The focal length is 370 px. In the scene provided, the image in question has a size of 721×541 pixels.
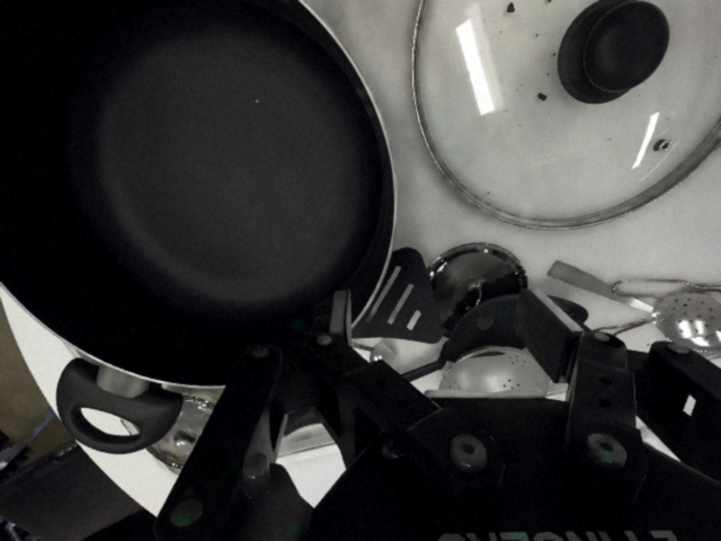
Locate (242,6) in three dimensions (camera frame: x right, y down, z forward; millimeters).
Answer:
(-75, -169, 237)

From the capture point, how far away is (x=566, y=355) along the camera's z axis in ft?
0.415

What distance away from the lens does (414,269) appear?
281 mm

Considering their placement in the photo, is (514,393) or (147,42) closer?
(514,393)

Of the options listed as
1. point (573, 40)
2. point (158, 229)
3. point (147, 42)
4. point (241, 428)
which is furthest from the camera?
point (158, 229)

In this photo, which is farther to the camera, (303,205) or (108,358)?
(303,205)

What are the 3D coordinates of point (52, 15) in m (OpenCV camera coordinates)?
(-0.168, -0.139, 0.202)

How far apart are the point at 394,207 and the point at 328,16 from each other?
0.516 feet

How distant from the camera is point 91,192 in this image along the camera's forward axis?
11.53 inches

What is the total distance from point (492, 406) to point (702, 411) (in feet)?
0.183

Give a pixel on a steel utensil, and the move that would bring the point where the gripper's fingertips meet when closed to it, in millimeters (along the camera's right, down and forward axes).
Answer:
(579, 278), offset (163, -6, 160)

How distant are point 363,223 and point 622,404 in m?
0.235

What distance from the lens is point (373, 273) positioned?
237 mm

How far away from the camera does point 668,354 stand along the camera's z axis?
0.354 ft

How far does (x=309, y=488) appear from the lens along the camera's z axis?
446mm

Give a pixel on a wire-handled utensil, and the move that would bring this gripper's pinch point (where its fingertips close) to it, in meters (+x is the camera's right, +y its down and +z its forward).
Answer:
[686, 327], offset (0.267, 0.038, 0.170)

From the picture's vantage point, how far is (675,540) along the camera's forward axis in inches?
2.41

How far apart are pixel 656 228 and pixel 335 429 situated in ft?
1.110

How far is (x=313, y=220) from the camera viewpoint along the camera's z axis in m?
0.310
